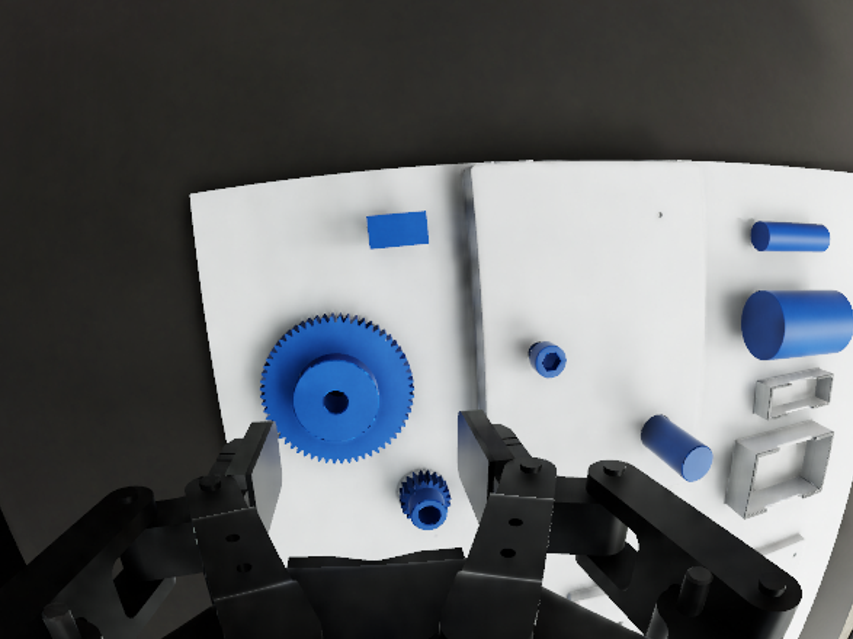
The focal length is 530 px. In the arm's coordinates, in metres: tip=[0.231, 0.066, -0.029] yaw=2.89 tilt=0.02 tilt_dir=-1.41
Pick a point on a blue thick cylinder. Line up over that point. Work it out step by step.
Blue thick cylinder: at (778, 334)
Spot straight below the gripper: (366, 400)
Gap right in the image ≈ 0.186 m
Gap up in the image ≈ 0.018 m
Image right, in the arm's axes = (cos(yaw), sin(yaw)) = (cos(2.89), sin(2.89)) = (-0.969, 0.249)
Image up, in the arm's axes = (-sin(yaw), cos(yaw)) = (-0.249, -0.969)
Move = gap right × image right + gap up × image up = 0.186 × (-0.969, 0.249) + 0.018 × (-0.249, -0.969) = (-0.185, 0.029) m
Goal = tip + move = (0.231, 0.066) + (-0.185, 0.029) = (0.046, 0.095) m
Distance to move = √((-0.185)² + 0.029²) = 0.187 m
Lined up before moving (within 0.02 m)? 0.187 ≥ 0.02, so no
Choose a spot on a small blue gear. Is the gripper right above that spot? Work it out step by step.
Small blue gear: at (422, 503)
Spot straight below the gripper: (366, 400)
Gap right in the image ≈ 0.020 m
Gap up in the image ≈ -0.045 m
Image right, in the arm's axes = (cos(yaw), sin(yaw)) = (cos(2.89), sin(2.89)) = (-0.969, 0.249)
Image up, in the arm's axes = (-sin(yaw), cos(yaw)) = (-0.249, -0.969)
Move = gap right × image right + gap up × image up = 0.020 × (-0.969, 0.249) + (-0.045) × (-0.249, -0.969) = (-0.008, 0.049) m
Goal = tip + move = (0.231, 0.066) + (-0.008, 0.049) = (0.223, 0.115) m
Distance to move = √((-0.008)² + 0.049²) = 0.050 m
Lined up (within 0.02 m)? 0.050 ≥ 0.02, so no
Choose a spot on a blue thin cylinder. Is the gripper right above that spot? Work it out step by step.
Blue thin cylinder: at (805, 234)
Spot straight below the gripper: (366, 400)
Gap right in the image ≈ 0.219 m
Gap up in the image ≈ 0.063 m
Image right, in the arm's axes = (cos(yaw), sin(yaw)) = (cos(2.89), sin(2.89)) = (-0.969, 0.249)
Image up, in the arm's axes = (-sin(yaw), cos(yaw)) = (-0.249, -0.969)
Move = gap right × image right + gap up × image up = 0.219 × (-0.969, 0.249) + 0.063 × (-0.249, -0.969) = (-0.228, -0.007) m
Goal = tip + move = (0.231, 0.066) + (-0.228, -0.007) = (0.003, 0.059) m
Distance to move = √((-0.228)² + (-0.007)²) = 0.228 m
Lined up (within 0.02 m)? 0.228 ≥ 0.02, so no
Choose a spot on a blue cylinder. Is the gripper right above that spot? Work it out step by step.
Blue cylinder: at (676, 452)
Spot straight below the gripper: (366, 400)
Gap right in the image ≈ 0.123 m
Gap up in the image ≈ -0.024 m
Image right, in the arm's axes = (cos(yaw), sin(yaw)) = (cos(2.89), sin(2.89)) = (-0.969, 0.249)
Image up, in the arm's axes = (-sin(yaw), cos(yaw)) = (-0.249, -0.969)
Move = gap right × image right + gap up × image up = 0.123 × (-0.969, 0.249) + (-0.024) × (-0.249, -0.969) = (-0.113, 0.054) m
Goal = tip + move = (0.231, 0.066) + (-0.113, 0.054) = (0.118, 0.120) m
Distance to move = √((-0.113)² + 0.054²) = 0.125 m
Lined up (within 0.02 m)? 0.125 ≥ 0.02, so no
